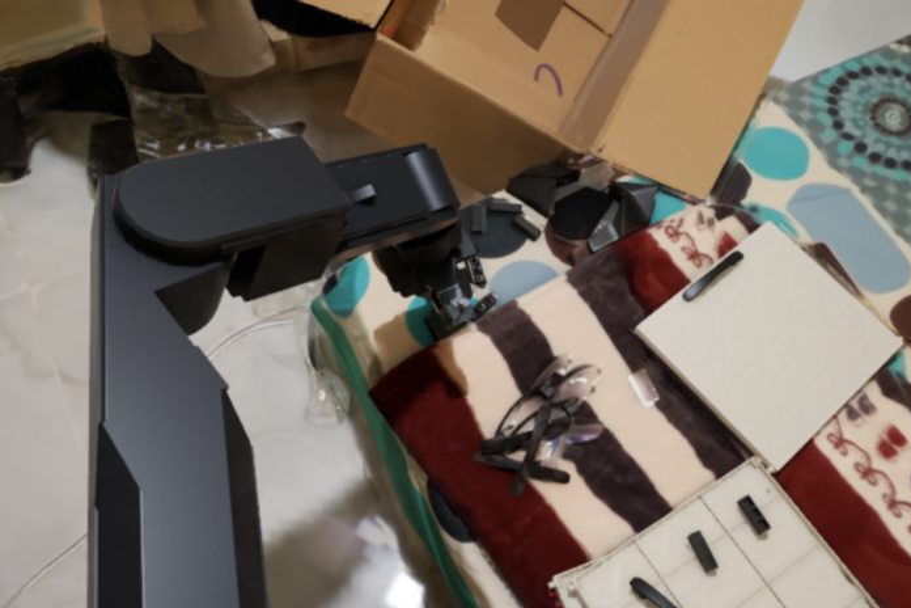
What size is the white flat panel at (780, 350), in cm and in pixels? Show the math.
Real size ≈ 24.0 cm
Endpoints: (703, 272), (838, 408)
Size in pixels = √((838 - 703)² + (408 - 272)²) = 192 px
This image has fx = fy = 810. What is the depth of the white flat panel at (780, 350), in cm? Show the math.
Depth = focal length · real size / size in pixels = 810 · 24.0 / 192 = 101.2 cm
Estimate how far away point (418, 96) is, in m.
1.203
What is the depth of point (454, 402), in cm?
96.9
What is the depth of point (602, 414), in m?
0.993
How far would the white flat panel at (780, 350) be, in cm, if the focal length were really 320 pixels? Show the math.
Depth = focal length · real size / size in pixels = 320 · 24.0 / 192 = 40.0 cm
